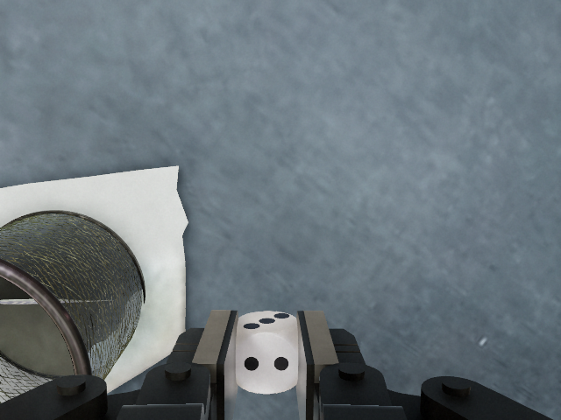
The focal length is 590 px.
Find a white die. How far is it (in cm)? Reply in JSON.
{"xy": [277, 352], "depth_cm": 14.7}
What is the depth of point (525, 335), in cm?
29.0
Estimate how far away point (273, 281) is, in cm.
28.5
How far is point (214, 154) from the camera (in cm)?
27.5
